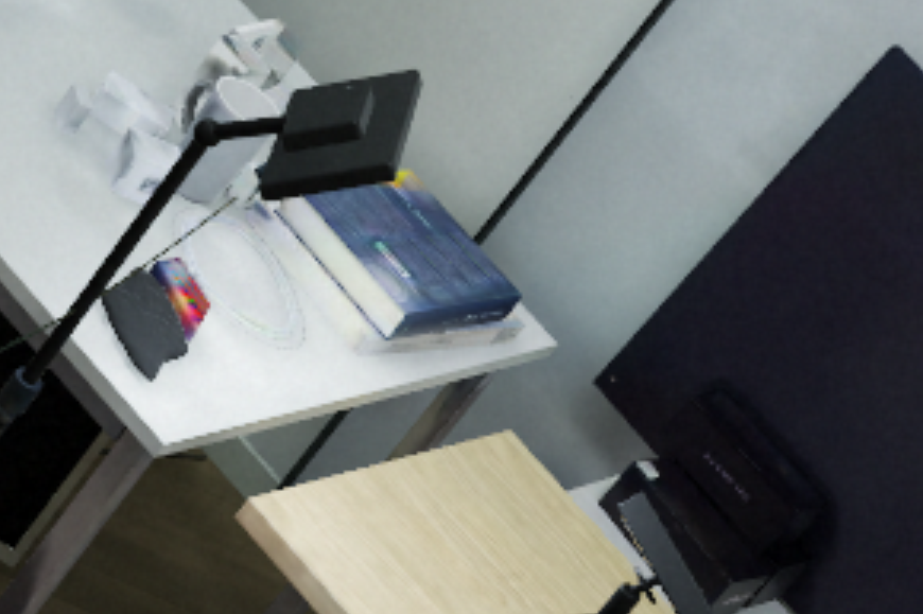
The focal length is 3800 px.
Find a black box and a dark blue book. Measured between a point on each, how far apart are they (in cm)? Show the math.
Black box: at (746, 497), depth ≈ 471.8 cm
Dark blue book: at (380, 243), depth ≈ 434.5 cm
Offset in the image plane ≈ 53.8 cm
Depth offset = 471.8 - 434.5 = 37.3 cm
Total distance = √(offset in the image plane² + depth offset²) = √(53.8² + 37.3²) = 65.5 cm
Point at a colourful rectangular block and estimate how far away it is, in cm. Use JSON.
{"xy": [160, 307], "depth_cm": 406.2}
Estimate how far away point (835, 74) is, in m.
4.782
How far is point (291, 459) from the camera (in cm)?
527.1
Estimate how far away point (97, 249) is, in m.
4.111
